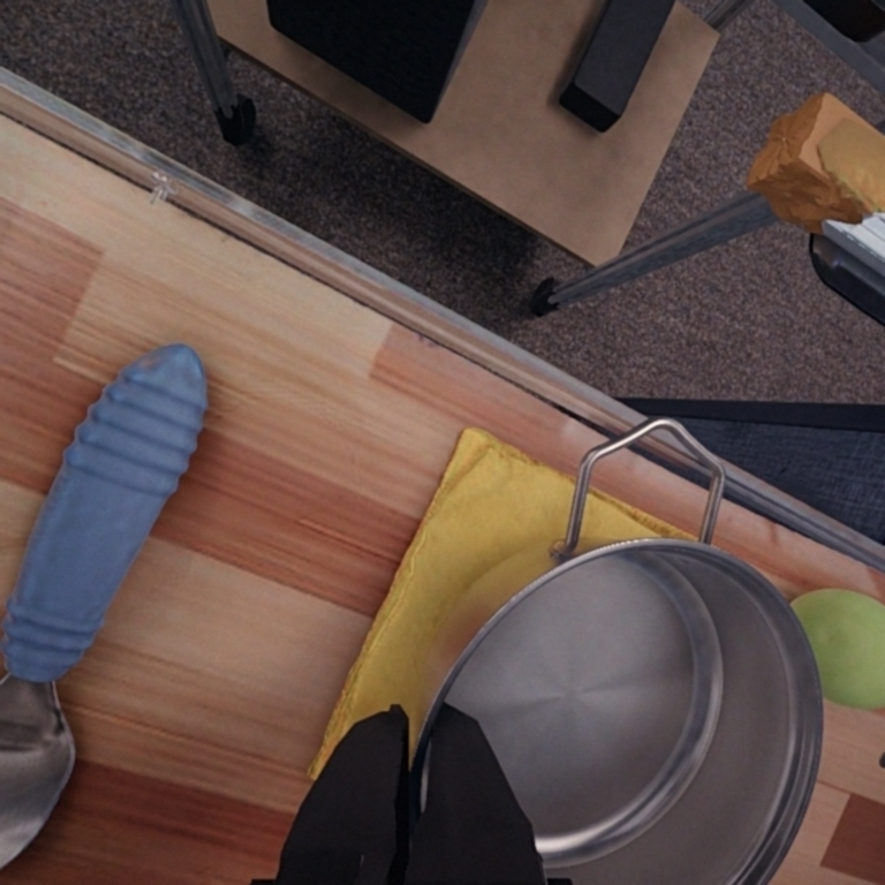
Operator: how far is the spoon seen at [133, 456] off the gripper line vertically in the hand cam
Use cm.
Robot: Up: 6.7 cm
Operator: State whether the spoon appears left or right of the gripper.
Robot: Left
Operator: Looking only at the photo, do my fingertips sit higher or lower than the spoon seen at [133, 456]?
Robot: Lower
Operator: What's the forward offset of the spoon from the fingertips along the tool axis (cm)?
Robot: Around 0.5 cm
